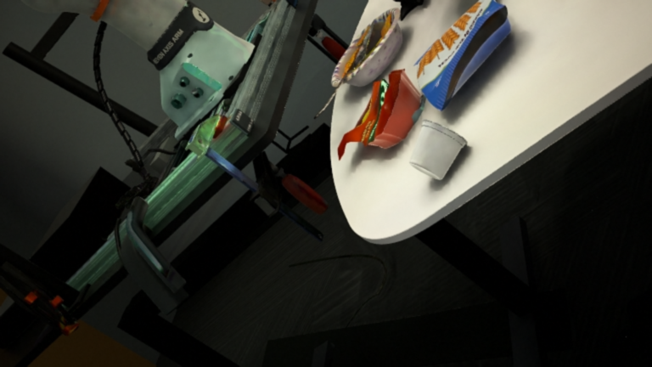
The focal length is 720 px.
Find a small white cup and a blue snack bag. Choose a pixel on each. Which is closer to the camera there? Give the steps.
Small white cup: pixel (435, 151), depth ~ 69.8 cm
Blue snack bag: pixel (482, 26), depth ~ 87.7 cm
Depths: 69.8 < 87.7
Answer: small white cup
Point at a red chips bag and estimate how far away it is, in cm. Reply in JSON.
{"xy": [400, 104], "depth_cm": 84.9}
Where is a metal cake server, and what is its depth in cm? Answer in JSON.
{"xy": [358, 60], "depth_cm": 110.0}
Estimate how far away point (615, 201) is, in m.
1.654
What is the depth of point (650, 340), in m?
1.344
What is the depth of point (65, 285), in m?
1.315
